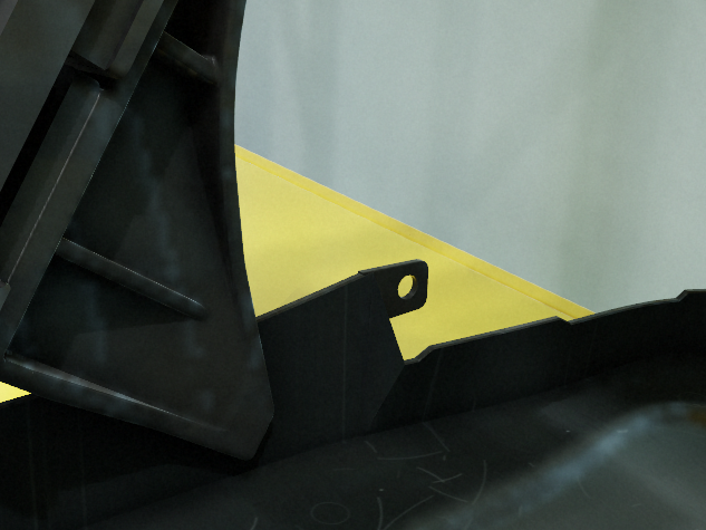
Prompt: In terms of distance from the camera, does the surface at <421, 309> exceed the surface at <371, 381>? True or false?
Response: True.

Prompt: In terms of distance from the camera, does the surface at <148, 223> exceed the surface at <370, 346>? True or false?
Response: False.

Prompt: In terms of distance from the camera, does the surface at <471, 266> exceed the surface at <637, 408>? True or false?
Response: True.

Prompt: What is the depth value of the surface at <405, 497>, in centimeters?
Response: By my estimate, the surface at <405, 497> is 27.4 cm from the camera.

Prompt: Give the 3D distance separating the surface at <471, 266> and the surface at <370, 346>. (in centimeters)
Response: The straight-line distance between the surface at <471, 266> and the surface at <370, 346> is 42.2 cm.

